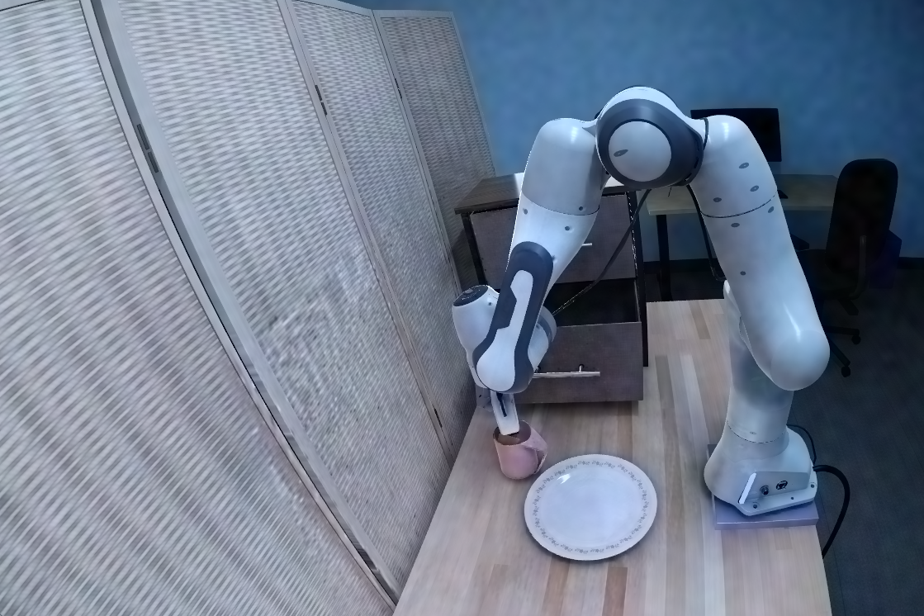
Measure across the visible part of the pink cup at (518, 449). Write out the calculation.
Actual span ≈ 9.8 cm
Edge pixels: (498, 456), (544, 441)
Span in the image = √((544 - 498)² + (456 - 441)²) = 48 px
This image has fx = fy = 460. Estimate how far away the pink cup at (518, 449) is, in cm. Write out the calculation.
Distance from the camera = focal length × actual span / span in the image = 460 × 9.8 / 48 = 93.9 cm
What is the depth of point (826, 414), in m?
1.592
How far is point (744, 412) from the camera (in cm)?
59.7
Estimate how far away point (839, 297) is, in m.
1.559
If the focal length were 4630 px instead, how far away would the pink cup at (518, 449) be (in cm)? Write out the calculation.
Distance from the camera = focal length × actual span / span in the image = 4630 × 9.8 / 48 = 945.3 cm
